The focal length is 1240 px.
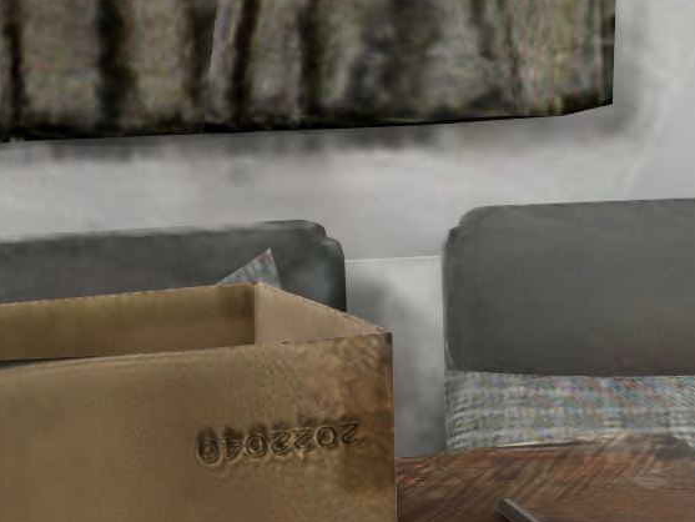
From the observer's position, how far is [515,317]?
2.001m

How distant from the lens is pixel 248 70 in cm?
214.3

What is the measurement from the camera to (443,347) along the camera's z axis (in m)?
2.158

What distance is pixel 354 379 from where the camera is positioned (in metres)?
0.399

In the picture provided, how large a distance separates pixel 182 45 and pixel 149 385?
180.2cm

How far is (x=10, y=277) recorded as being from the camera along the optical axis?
1.890 metres

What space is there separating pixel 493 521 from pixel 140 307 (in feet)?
0.613

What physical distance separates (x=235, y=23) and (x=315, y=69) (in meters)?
0.159

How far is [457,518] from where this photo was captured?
0.565 m

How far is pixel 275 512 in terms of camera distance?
39.5 cm

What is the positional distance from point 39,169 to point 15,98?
12.8 cm

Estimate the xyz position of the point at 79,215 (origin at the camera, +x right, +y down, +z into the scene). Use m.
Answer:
(-0.466, -0.080, 2.130)

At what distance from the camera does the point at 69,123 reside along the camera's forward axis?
2106 mm

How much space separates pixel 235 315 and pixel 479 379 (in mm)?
1360

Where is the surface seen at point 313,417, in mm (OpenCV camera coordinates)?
(-11, 50, 396)

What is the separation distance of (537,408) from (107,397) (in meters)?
1.501

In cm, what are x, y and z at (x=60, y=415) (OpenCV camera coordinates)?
(-8.8, 4.7, 37.6)

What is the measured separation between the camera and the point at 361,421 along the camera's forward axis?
401mm
